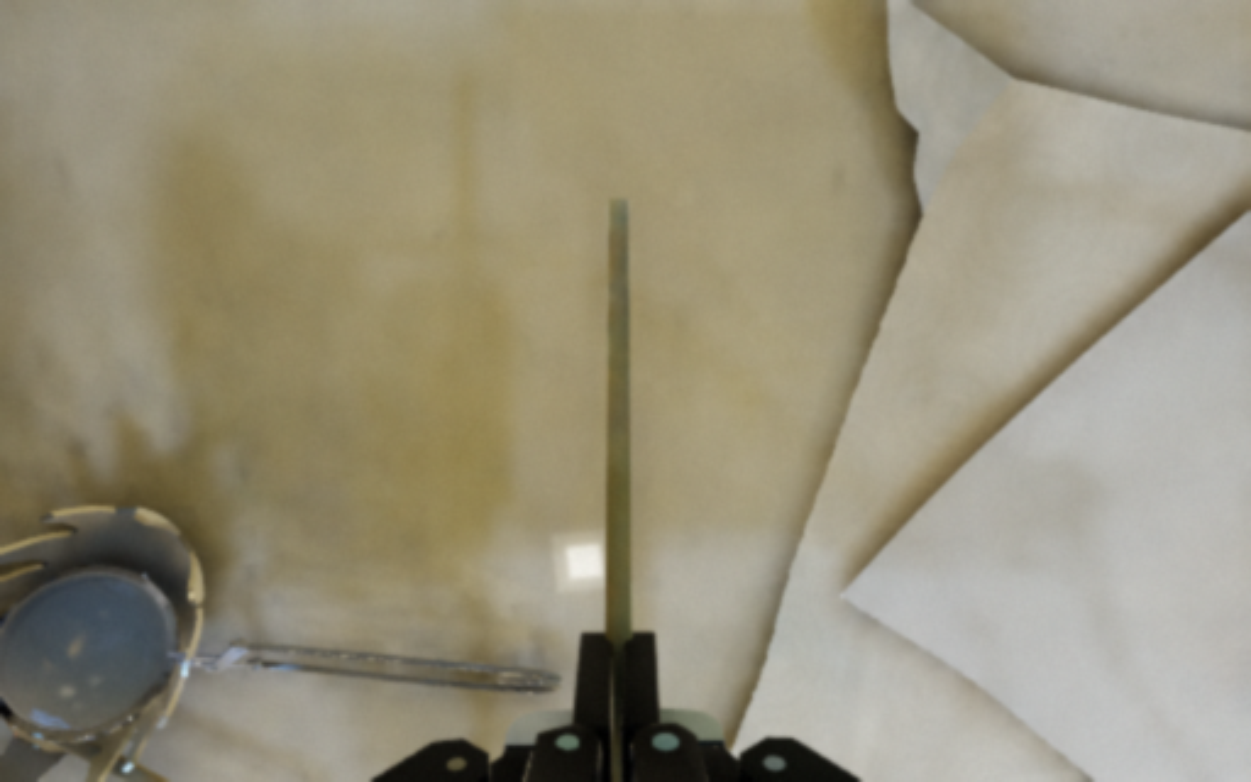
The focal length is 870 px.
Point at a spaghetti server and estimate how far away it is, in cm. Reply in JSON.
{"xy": [138, 551], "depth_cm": 24.9}
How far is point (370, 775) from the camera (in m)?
0.275
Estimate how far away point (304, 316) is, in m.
0.242
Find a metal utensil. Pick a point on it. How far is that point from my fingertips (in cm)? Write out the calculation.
Where the fingertips would meet: pixel (618, 672), depth: about 19.6 cm
Metal utensil: pixel (52, 661), depth: about 21.9 cm
Ahead = object depth - fingertip depth = 21.9 - 19.6 = 2.3 cm
Right of the fingertips: about -14.2 cm
Down from the fingertips: about 0.5 cm
Straight-line distance = sqrt(ahead^2 + right^2 + down^2) = sqrt(2.3^2 + (-14.2)^2 + 0.5^2) = 14.4 cm
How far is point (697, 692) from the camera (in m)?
0.269
